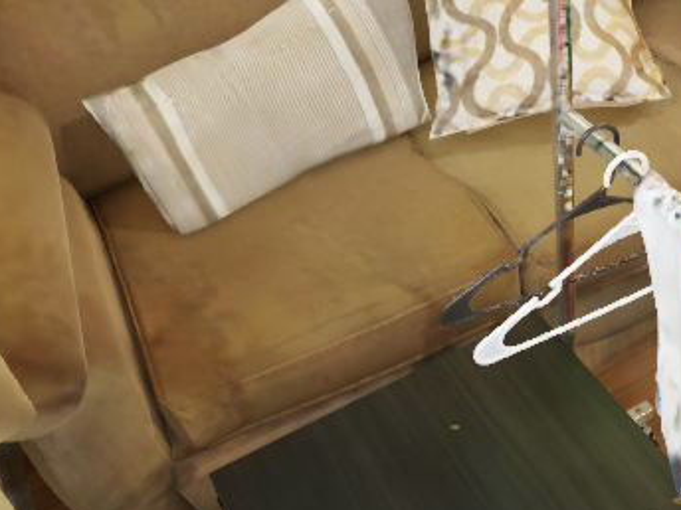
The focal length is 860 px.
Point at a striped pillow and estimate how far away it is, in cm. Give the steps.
Location: (260, 131)
Edge pixels: (132, 167), (413, 34)
Size in the image = √((413 - 132)² + (167 - 34)²) = 311 px
Physical size ≈ 57.5 cm
Depth = focal length · physical size / size in the image = 860 · 57.5 / 311 = 159.0 cm
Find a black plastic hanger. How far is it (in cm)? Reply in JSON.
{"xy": [460, 311], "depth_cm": 106.0}
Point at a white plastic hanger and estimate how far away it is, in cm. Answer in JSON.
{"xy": [489, 350], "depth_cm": 103.9}
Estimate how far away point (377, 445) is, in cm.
121.8
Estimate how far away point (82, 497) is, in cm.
129.3
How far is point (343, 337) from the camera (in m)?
1.361
